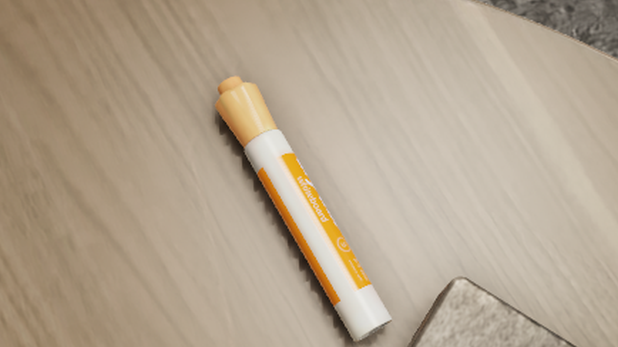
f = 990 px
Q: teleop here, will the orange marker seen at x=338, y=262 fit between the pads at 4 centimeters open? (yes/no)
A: Yes.
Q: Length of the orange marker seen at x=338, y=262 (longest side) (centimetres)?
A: 9.3 centimeters.
